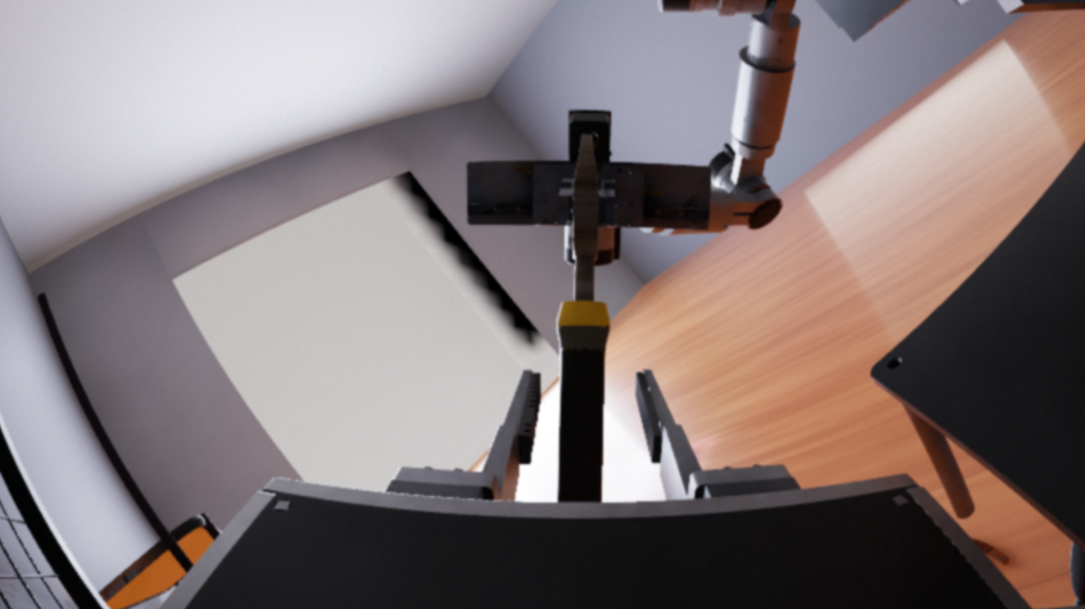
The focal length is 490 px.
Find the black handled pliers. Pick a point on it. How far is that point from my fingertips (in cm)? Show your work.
Where the fingertips would meet: at (587, 384), depth ≈ 20.8 cm
Black handled pliers: at (581, 474), depth ≈ 18.8 cm
Forward = object depth - fingertip depth = 18.8 - 20.8 = -2.0 cm
Right of the fingertips ≈ -0.3 cm
Down from the fingertips ≈ 3.4 cm
Straight-line distance = √(forward² + right² + down²) = √((-2.0)² + (-0.3)² + 3.4²) = 4.0 cm
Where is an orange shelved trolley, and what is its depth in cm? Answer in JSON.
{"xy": [177, 547], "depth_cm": 48.9}
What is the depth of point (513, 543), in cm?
8.6
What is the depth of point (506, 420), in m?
0.164
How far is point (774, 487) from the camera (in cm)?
10.4
